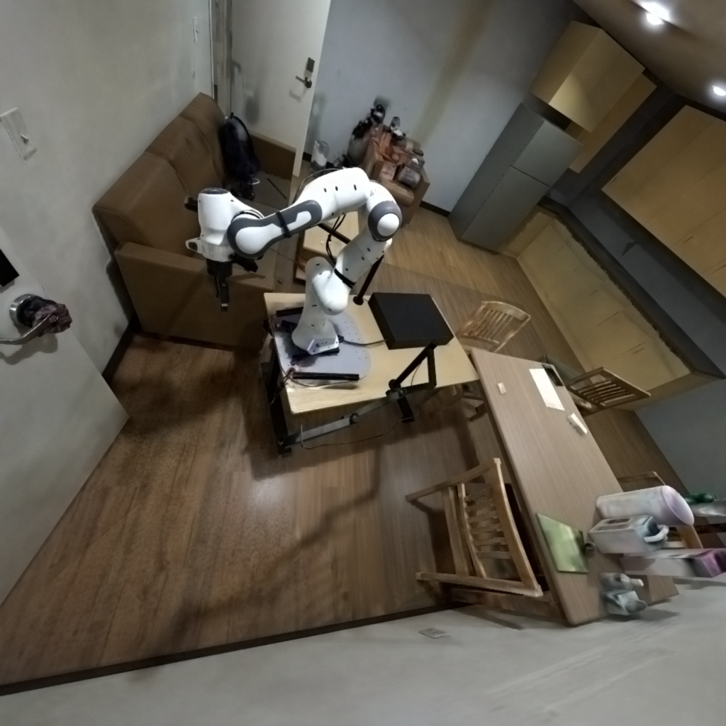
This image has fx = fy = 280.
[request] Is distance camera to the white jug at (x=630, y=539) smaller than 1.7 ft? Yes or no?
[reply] no
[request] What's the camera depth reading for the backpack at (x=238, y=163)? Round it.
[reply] 7 ft
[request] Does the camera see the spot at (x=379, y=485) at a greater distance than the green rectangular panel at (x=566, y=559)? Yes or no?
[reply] yes
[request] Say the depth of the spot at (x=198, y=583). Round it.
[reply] 4 ft
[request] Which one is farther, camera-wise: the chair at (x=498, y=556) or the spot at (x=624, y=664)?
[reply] the chair at (x=498, y=556)
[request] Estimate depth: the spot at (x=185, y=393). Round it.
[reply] 6 ft
